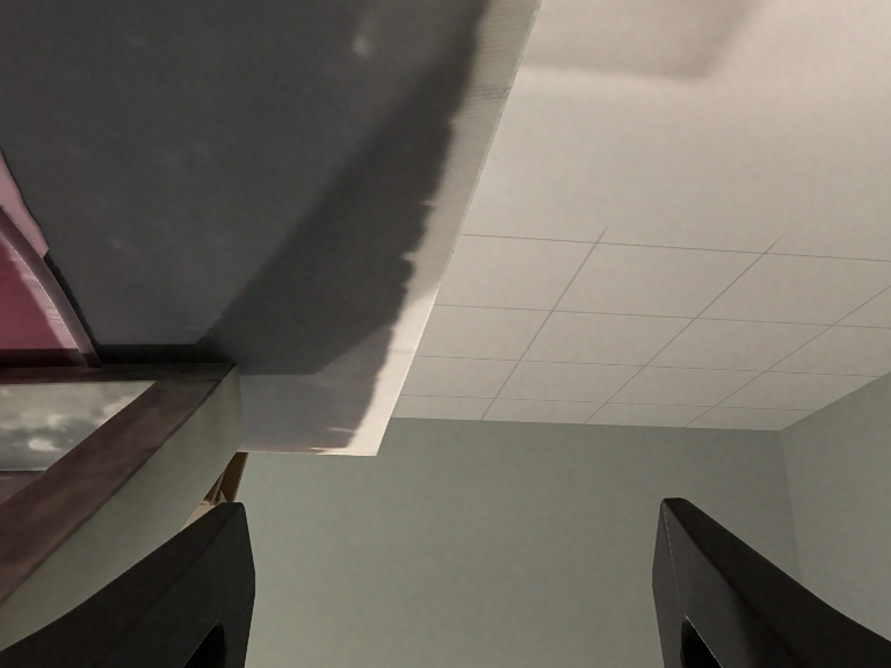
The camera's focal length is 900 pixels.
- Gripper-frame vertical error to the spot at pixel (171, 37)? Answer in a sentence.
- According to the wrist camera, the spot at pixel (171, 37) sits relative to the claw's center line at 38 mm up.
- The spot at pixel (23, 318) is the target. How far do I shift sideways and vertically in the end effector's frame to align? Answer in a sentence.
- Aligning the claw with the spot at pixel (23, 318) in the gripper frame takes 174 mm to the left and 91 mm down.
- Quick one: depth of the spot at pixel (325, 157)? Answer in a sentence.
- From where the picture was taken, the spot at pixel (325, 157) is about 255 mm away.
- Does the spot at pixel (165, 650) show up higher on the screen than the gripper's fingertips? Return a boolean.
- False.
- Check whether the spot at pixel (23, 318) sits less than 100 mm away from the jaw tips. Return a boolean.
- false
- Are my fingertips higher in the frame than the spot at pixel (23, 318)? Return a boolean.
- False.
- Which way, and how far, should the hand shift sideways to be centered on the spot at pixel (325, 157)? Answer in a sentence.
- The horizontal offset in the image from the tool tip to the spot at pixel (325, 157) is 37 mm to the left.
